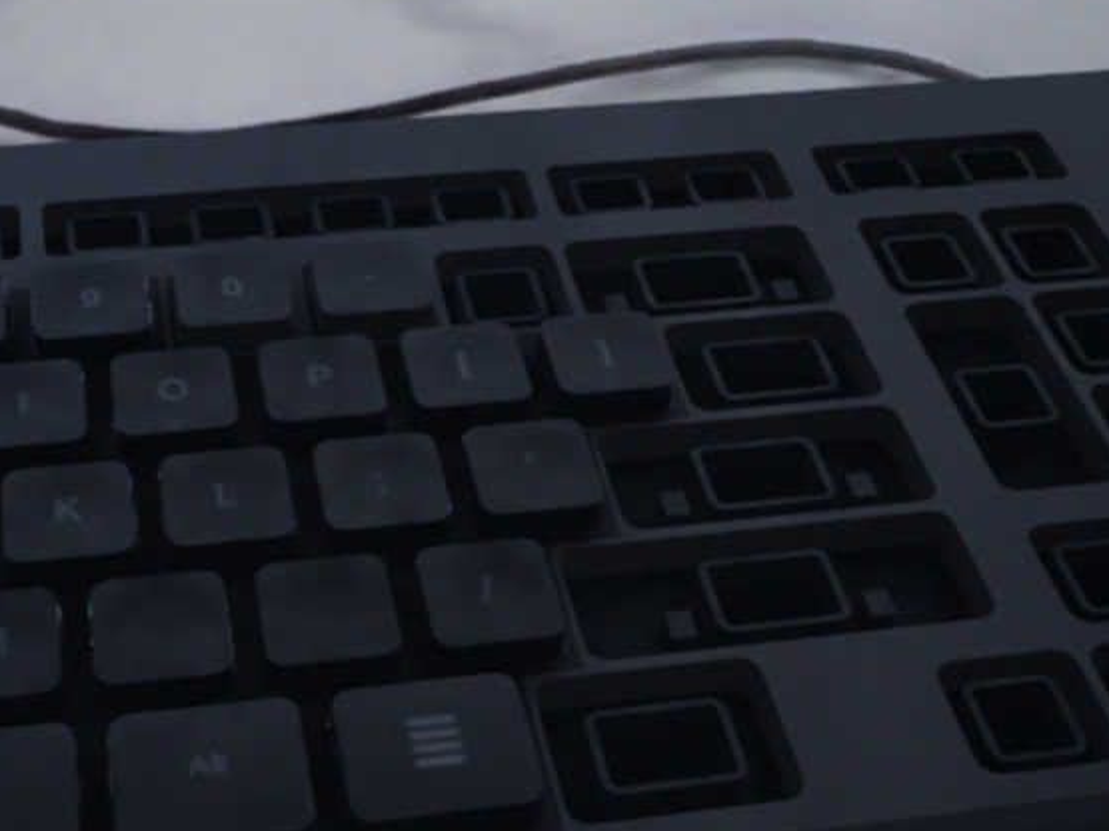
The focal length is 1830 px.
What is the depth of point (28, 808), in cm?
19.0
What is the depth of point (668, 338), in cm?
25.6
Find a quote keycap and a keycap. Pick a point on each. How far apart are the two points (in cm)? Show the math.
Quote keycap: pixel (532, 500), depth ≈ 22.4 cm
Keycap: pixel (108, 310), depth ≈ 24.6 cm
Gap in the image plane ≈ 6.0 cm
Depth gap = 24.6 − 22.4 = 2.2 cm
Total distance = √(gap in the image plane² + depth gap²) = √(6.0² + 2.2²) = 6.4 cm
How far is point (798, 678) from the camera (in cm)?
21.1
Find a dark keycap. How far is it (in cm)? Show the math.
Position in the image: (362, 274)
Edge pixels: (309, 293), (427, 284)
Span in pixels = √((427 − 309)² + (293 − 284)²) = 118 px
Real span ≈ 1.6 cm
Distance from the camera = focal length × real span / span in pixels = 1830 × 1.6 / 118 = 24.8 cm
